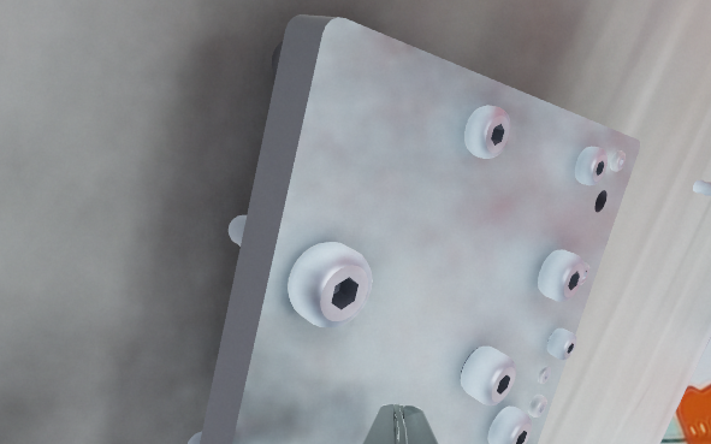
Depth of the silver screw near 484,365 from the viewer?
11.7cm
Work out how far the spot at 594,159 is from the camera's viewpoint.
12.3cm
More than 4cm between the camera and the spot at 330,196?
yes
I need to know: is the spot at 599,430 nearer the camera than the spot at 25,265 is?
no
Can you tell how far the spot at 403,71 is from the camera?
8.3cm
